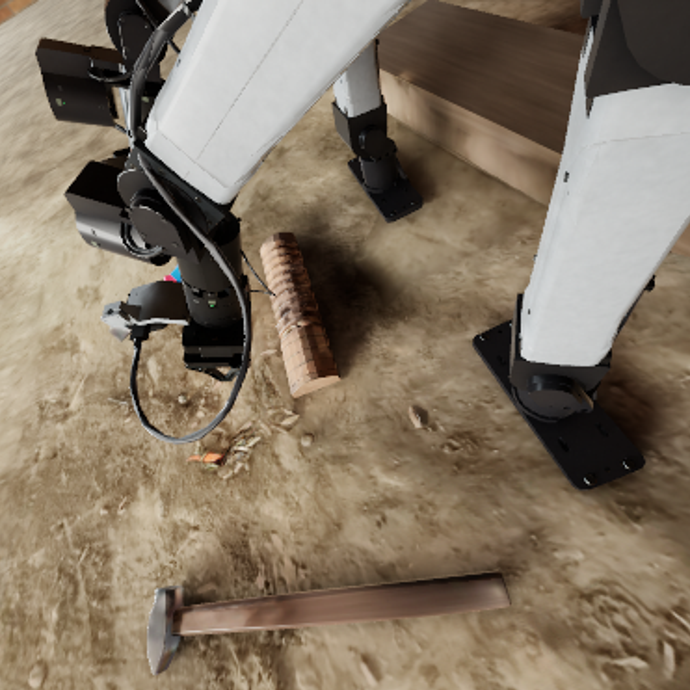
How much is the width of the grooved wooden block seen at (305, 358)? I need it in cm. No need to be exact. 7 centimeters wide.
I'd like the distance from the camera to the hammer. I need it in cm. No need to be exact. The depth is 36 centimeters.
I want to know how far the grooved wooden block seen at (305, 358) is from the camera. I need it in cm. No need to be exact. Somewhere near 47 centimeters.
